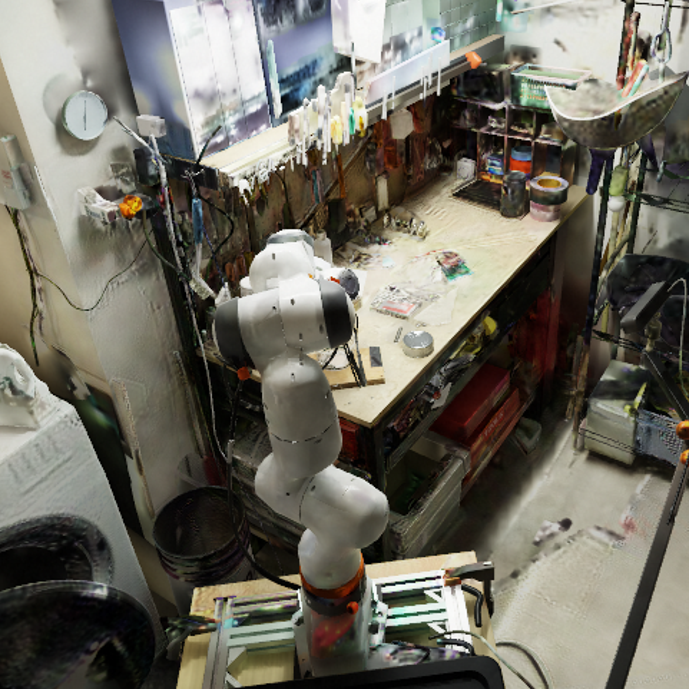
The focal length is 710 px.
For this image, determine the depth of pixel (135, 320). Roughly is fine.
The camera is 1.9 m from pixel (135, 320).
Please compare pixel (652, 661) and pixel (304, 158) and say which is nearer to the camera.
Pixel (304, 158).
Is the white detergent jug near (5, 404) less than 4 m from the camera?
Yes.
